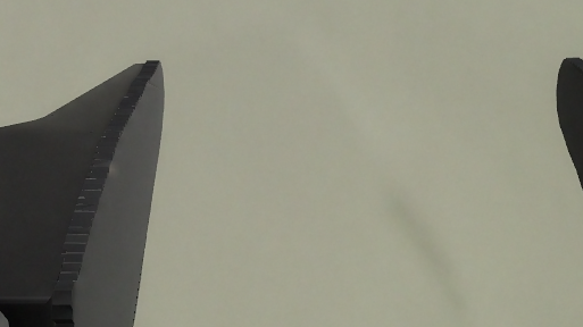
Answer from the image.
Checking: how far is the spot at pixel column 213, row 181 from my camera right now in m? Leave out the unit.
0.261

Tell me how far into the scene the spot at pixel column 309, row 252 sits, measured from the camera. Give it in m. Leave out the unit.
0.257

Estimate depth: the spot at pixel column 342, row 301. Give it in m. Leave out the unit.
0.254

How far back from the lens is the spot at pixel column 548, row 165 in m? Leave out the unit.
0.268

I want to know how far the spot at pixel column 504, row 293 is from the camera. Give it in m. Leave out the unit.
0.257

Say how far the spot at pixel column 78, row 270 is from the spot at pixel column 309, row 252. Give it in m. Leave out the unit.
0.183

